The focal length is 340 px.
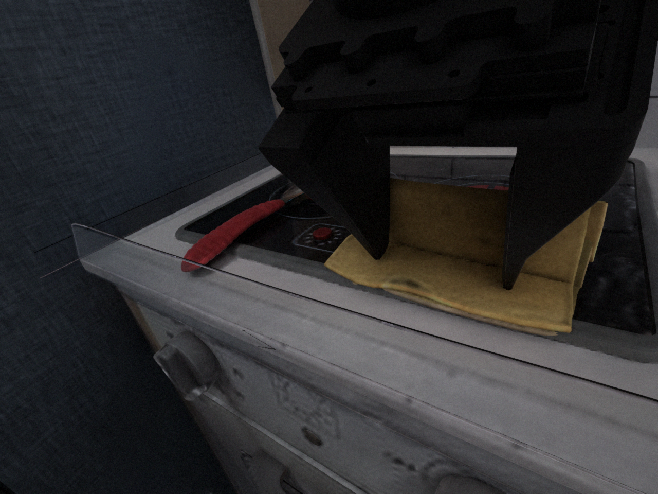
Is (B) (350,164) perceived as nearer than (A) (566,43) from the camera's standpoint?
No

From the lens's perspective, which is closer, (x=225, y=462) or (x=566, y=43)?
(x=566, y=43)

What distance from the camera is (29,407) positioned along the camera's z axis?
31.0 centimetres

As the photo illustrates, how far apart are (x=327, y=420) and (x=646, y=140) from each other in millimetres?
305

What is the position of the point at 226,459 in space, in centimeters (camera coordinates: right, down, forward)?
(-10.4, 21.6, 34.7)

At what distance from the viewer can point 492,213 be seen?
0.472 feet

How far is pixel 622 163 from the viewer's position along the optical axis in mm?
70

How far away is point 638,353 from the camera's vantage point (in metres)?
0.109

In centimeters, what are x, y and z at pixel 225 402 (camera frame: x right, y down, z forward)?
(-7.9, 11.9, 26.1)

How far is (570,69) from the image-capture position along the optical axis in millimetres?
65

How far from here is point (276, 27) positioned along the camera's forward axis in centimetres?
31.7

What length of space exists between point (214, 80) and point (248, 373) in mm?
358

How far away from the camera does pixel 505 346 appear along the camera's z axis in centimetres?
12.4

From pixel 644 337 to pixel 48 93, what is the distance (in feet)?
1.357

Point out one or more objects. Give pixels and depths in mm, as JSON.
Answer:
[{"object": "oven knob", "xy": [186, 353], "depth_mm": 212}]

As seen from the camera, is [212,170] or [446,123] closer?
[446,123]

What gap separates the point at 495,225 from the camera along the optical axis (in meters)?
0.145
